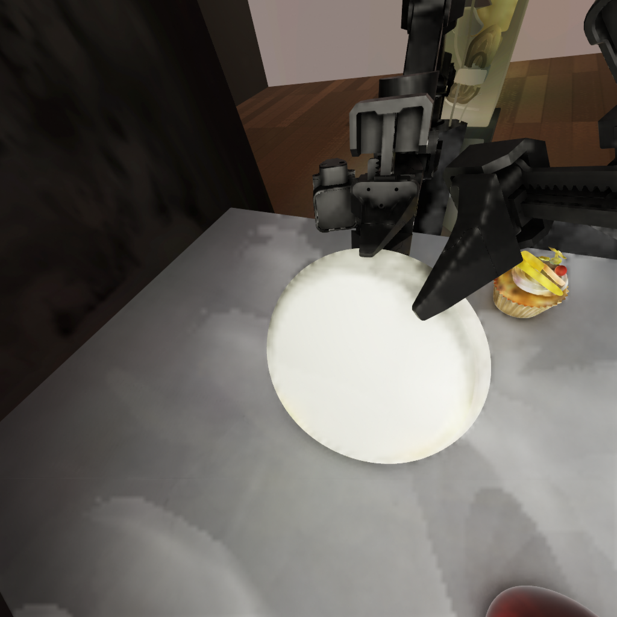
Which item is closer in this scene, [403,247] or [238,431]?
[403,247]

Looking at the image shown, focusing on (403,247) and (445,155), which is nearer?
(403,247)

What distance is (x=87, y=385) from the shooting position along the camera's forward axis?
1.222 feet

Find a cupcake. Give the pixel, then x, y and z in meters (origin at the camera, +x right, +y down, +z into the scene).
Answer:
[532, 293], at (0.239, -0.016, 0.283)

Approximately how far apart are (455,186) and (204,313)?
1.226ft

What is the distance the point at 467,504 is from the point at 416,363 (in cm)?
13.8

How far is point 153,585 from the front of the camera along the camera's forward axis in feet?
0.74

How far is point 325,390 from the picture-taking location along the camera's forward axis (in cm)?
22.9

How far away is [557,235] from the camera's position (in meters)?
0.43

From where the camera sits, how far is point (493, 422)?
0.833ft

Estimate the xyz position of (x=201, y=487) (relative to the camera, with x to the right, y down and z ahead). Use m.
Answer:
(-0.108, 0.180, 0.266)

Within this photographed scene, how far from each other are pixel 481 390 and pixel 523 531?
123mm

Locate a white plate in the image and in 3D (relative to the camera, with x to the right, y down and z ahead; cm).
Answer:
(331, 363), at (2.0, 4.6, 22.3)

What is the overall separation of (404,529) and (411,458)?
64 millimetres

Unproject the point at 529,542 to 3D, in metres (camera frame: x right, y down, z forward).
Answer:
(0.168, 0.178, 0.201)

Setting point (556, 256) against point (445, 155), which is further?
point (445, 155)

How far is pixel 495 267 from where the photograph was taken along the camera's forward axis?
14.7cm

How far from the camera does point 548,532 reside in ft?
0.67

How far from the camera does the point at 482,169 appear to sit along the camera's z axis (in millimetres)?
135
